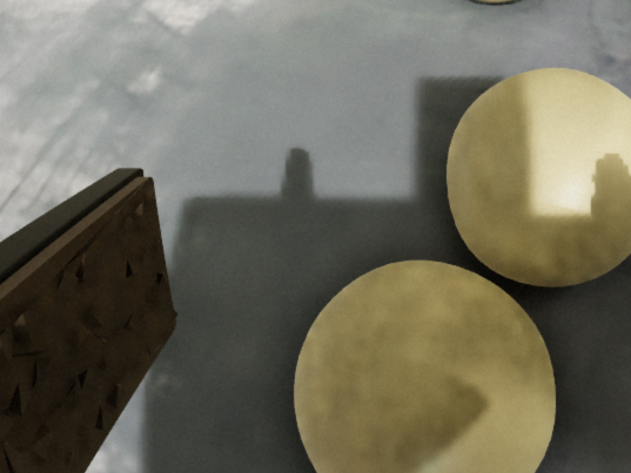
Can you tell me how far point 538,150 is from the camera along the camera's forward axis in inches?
4.84

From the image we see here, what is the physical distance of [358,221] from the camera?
16.4cm

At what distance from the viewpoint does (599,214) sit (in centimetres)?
12.1

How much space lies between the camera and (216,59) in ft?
0.66

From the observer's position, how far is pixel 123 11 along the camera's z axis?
223 mm

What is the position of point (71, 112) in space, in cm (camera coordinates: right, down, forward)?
(-8.9, -4.3, 20.0)

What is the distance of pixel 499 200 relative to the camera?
0.13 metres

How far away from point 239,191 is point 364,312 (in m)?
0.07

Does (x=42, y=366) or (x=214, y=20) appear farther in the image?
(x=214, y=20)

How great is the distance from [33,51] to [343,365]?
0.630ft

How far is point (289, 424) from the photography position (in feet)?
0.46

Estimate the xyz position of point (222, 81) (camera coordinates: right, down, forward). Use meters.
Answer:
(-0.032, -0.052, 0.196)

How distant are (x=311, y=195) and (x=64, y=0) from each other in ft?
0.52

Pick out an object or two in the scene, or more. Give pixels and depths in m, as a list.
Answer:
- raw dough ball (414, 397): 0.101 m

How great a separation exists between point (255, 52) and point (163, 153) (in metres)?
0.05

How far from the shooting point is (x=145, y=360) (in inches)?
3.04
